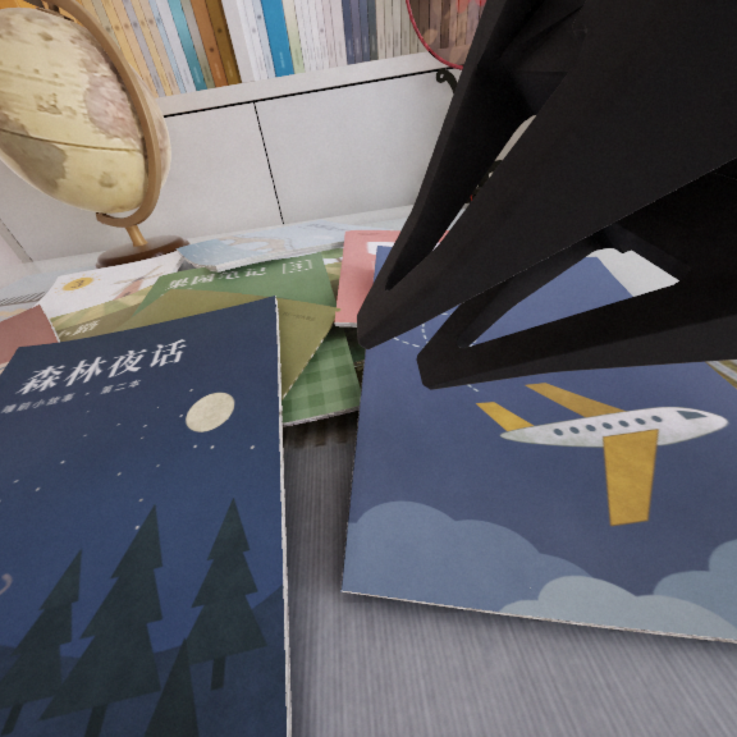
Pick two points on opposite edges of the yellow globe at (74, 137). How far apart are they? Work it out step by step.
Real size ≈ 18.3 cm
Endpoints: (21, 177), (146, 85)
Size in the image = √((146 − 21)² + (177 − 85)²) = 155 px
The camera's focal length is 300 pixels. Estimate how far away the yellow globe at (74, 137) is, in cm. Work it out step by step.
Depth = focal length × real size / size in the image = 300 × 18.3 / 155 = 35.4 cm
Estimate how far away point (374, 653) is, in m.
0.09
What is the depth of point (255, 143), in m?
0.49
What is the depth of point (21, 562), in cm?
10.5
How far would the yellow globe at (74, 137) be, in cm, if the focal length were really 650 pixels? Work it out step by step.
Depth = focal length × real size / size in the image = 650 × 18.3 / 155 = 76.7 cm
